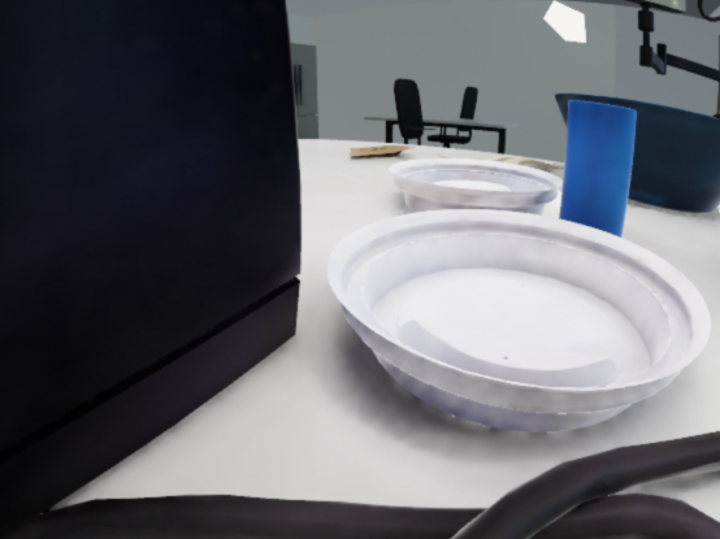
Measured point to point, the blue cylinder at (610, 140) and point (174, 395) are 0.158m apart.
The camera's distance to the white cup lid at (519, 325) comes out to 0.096m.
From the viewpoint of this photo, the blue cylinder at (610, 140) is 0.127m away.
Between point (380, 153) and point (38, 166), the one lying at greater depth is point (380, 153).
